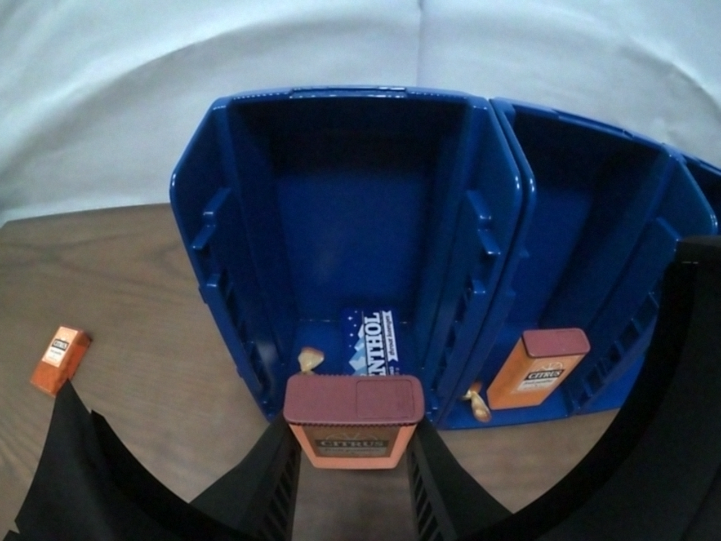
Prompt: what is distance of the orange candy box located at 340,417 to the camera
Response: 3.2 inches

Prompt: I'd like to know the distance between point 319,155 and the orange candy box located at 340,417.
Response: 4.7 inches

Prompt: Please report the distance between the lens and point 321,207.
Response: 6.7 inches

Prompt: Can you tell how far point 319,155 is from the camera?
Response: 6.0 inches

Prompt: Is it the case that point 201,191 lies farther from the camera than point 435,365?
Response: no

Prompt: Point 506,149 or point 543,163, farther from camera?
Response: point 543,163

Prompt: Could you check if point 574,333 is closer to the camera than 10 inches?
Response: yes

